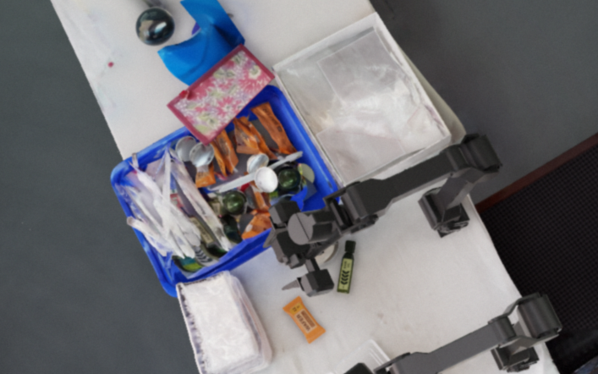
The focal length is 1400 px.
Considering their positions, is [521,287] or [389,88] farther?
[521,287]

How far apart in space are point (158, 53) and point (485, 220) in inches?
33.17

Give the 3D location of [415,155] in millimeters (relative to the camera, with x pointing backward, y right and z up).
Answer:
(-2877, 239, 65)

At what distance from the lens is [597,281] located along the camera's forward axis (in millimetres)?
3168

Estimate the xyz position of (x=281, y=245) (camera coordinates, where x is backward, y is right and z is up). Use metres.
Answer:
(-2.530, -0.032, -0.106)

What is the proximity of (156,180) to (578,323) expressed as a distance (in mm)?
998

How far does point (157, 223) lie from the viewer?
291.1 cm

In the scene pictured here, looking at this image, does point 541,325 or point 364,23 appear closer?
point 541,325

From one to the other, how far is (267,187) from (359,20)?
401 mm

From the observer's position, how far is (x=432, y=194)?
109.36 inches

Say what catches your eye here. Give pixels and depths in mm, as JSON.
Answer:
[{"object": "glossy black ball", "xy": [147, 30], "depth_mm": 3032}, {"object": "wrapped pack", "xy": [214, 312], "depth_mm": 2781}, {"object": "pink patterned rectangle", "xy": [201, 99], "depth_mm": 2973}]

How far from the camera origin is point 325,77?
298.1 cm

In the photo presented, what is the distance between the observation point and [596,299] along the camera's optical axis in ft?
10.360

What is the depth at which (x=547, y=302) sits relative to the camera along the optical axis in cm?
247.8

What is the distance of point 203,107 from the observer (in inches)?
116.71

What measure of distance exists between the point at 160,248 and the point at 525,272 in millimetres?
856

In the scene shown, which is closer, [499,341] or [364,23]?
[499,341]

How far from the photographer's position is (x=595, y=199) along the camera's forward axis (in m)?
3.222
